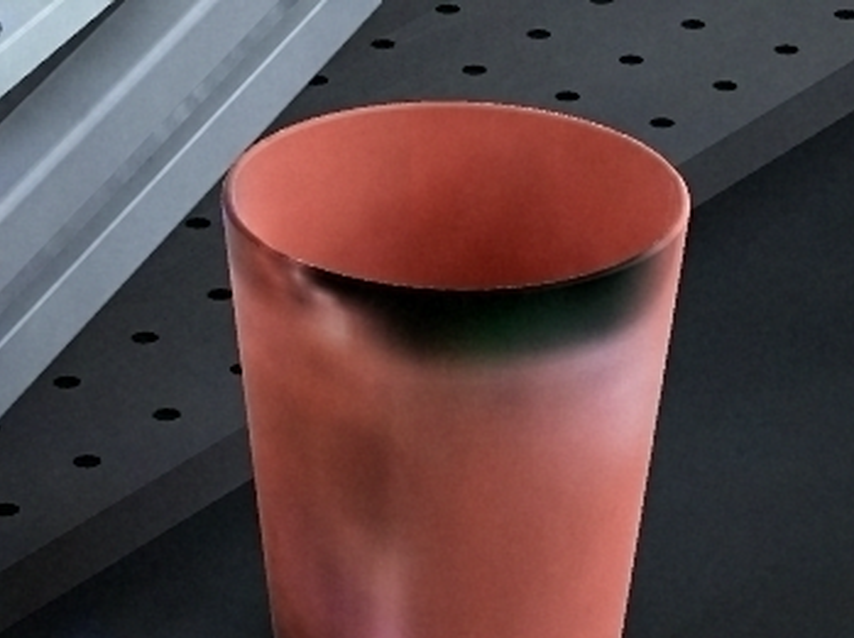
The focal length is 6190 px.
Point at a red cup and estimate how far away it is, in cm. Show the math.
Pixel: (412, 233)
Endpoints: (247, 415), (655, 415)
Apparent span = 655 − 247 = 408 px
True span ≈ 7.5 cm
Distance from the camera = focal length × true span ÷ apparent span = 6190 × 7.5 ÷ 408 = 113.8 cm
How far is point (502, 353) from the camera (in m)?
1.097
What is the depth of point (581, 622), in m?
1.141
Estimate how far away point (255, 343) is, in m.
1.121
